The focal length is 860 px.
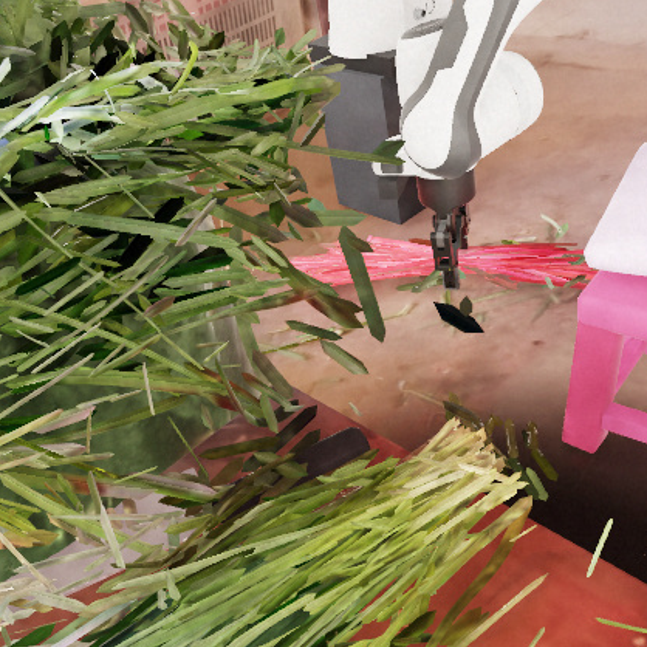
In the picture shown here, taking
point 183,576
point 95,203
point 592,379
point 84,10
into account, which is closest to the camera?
point 183,576

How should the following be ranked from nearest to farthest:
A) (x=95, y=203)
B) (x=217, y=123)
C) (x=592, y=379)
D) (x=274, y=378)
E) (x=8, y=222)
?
(x=8, y=222) → (x=217, y=123) → (x=95, y=203) → (x=274, y=378) → (x=592, y=379)

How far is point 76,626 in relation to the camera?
20.77 inches

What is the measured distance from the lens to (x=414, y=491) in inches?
20.19

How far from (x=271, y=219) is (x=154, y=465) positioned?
8.05 inches

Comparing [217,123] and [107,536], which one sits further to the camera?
[217,123]

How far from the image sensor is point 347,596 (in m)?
0.471

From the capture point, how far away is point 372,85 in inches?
48.53

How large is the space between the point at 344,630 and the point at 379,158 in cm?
27.4

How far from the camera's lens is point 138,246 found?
50.6cm

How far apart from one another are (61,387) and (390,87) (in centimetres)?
82.7

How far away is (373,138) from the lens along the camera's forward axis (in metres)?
1.290

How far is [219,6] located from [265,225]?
115.4 centimetres

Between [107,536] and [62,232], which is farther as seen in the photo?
[62,232]

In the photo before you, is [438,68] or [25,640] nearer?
[25,640]

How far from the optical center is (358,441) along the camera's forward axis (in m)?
0.586

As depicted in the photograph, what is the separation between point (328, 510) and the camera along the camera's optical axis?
1.847 feet

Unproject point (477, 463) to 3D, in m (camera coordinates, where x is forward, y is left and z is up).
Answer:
(0.576, -0.103, -0.094)

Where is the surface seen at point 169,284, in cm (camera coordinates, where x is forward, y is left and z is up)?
(53.0, 9.4, 2.4)

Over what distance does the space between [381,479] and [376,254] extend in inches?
29.71

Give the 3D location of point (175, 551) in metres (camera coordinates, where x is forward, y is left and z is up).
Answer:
(0.502, 0.086, -0.133)

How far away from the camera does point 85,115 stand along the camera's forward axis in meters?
0.475

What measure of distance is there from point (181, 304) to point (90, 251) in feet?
0.220
